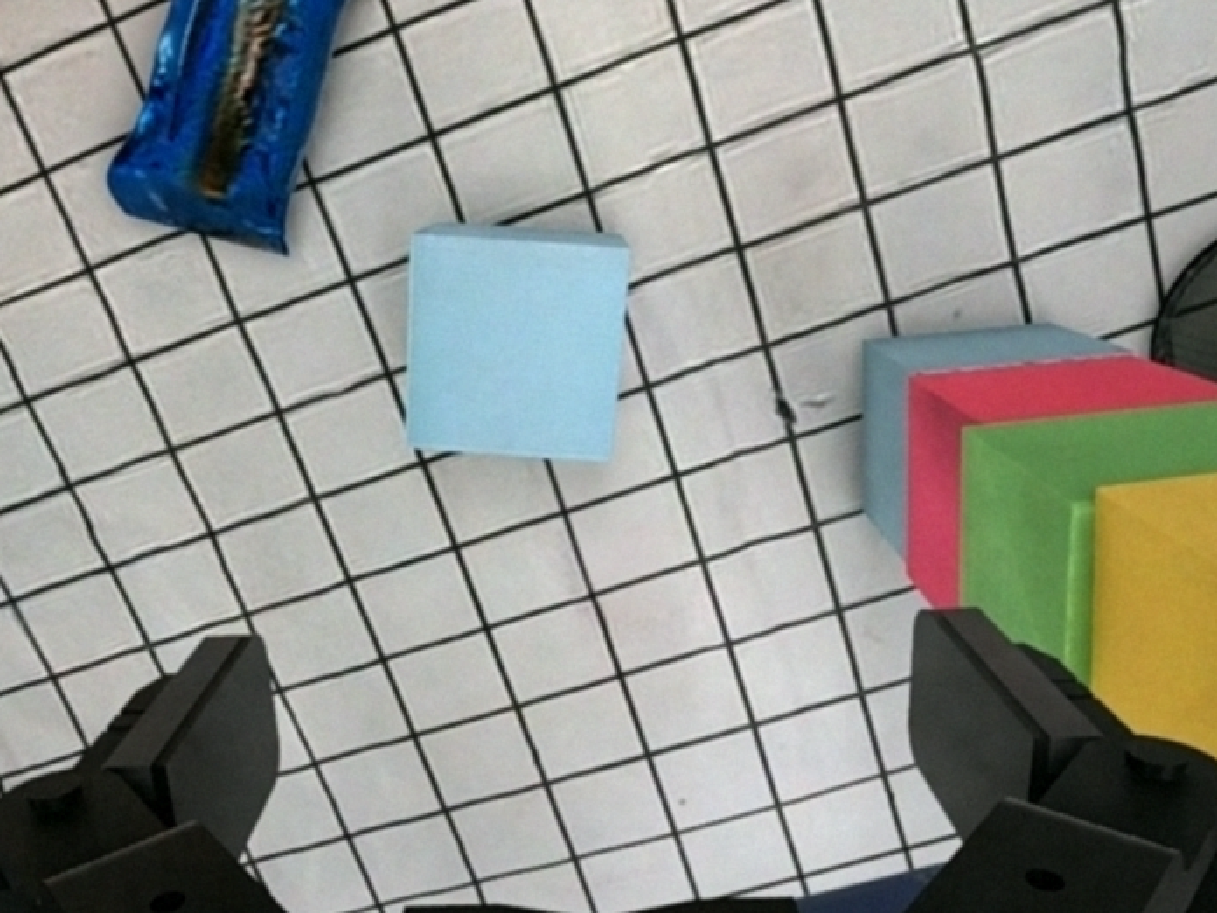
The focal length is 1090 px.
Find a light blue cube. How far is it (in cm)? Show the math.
Location: (542, 312)
Endpoints: (505, 454), (521, 227)
Size in pixels = √((521 - 505)² + (454 - 227)²) = 228 px
Real size ≈ 8.0 cm
Distance = focal length · real size / size in pixels = 1090 · 8.0 / 228 = 38.2 cm
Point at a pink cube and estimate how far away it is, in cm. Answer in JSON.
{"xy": [934, 571], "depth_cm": 34.3}
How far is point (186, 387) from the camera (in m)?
0.437
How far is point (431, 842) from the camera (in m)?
0.498
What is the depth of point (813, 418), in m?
0.429
